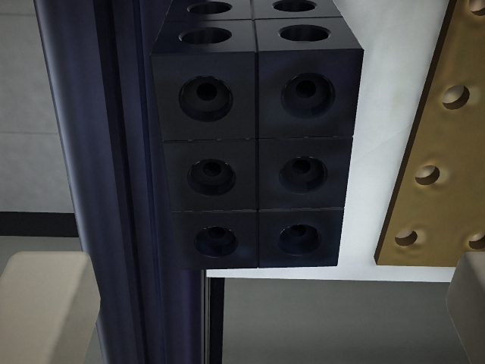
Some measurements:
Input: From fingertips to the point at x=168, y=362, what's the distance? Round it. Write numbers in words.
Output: five inches
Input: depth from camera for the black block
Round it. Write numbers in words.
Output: four inches
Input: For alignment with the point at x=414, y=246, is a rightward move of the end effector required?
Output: yep
